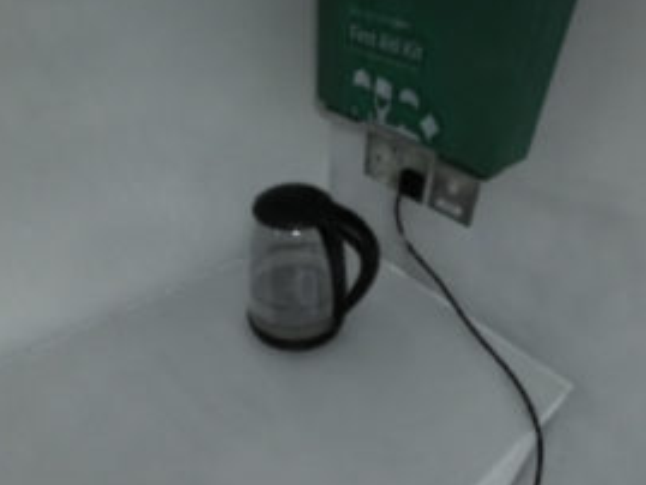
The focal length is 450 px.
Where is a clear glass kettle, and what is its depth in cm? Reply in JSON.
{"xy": [291, 224], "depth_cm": 59.5}
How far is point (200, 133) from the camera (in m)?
0.704
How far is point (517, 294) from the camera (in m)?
0.692
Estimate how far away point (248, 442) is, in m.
0.592
